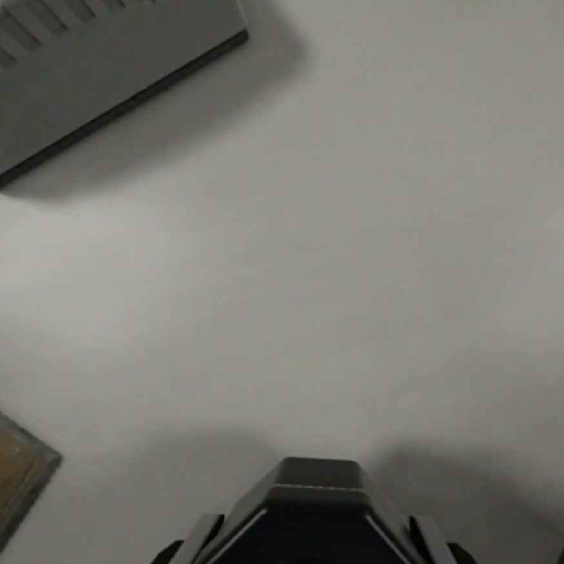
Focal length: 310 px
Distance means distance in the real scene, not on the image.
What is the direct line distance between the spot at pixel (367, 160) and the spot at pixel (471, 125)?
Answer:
Going straight from the spot at pixel (367, 160) to the spot at pixel (471, 125) covers 50 mm.
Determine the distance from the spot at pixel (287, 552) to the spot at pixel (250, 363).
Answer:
The distance of the spot at pixel (287, 552) from the spot at pixel (250, 363) is about 76 mm.
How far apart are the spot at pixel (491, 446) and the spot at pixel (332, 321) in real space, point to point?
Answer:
The distance from the spot at pixel (491, 446) to the spot at pixel (332, 321) is 81 mm.
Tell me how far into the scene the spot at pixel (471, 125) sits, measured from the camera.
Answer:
The camera is separated from the spot at pixel (471, 125) by 129 mm.
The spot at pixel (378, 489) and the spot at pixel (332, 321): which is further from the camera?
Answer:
Seen from the camera, of the spot at pixel (378, 489) and the spot at pixel (332, 321) the further one is the spot at pixel (332, 321).
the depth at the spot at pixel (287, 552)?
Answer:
The spot at pixel (287, 552) appears at a camera distance of 61 mm.
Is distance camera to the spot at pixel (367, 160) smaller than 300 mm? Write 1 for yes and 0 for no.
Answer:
1
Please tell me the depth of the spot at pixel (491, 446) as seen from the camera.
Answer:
Relative to the camera, the spot at pixel (491, 446) sits at a depth of 109 mm.
